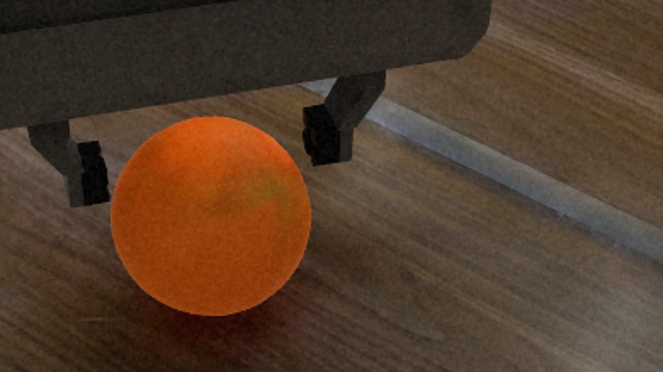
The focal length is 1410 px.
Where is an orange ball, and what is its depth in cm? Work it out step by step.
Position in the image: (213, 225)
Edges: (110, 216), (310, 216)
Span in the image = 310 - 110 = 200 px
True span ≈ 7.5 cm
Depth = focal length · true span / span in the image = 1410 · 7.5 / 200 = 52.9 cm
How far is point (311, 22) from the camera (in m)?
0.475
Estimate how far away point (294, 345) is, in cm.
54.9
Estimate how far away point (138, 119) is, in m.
0.657
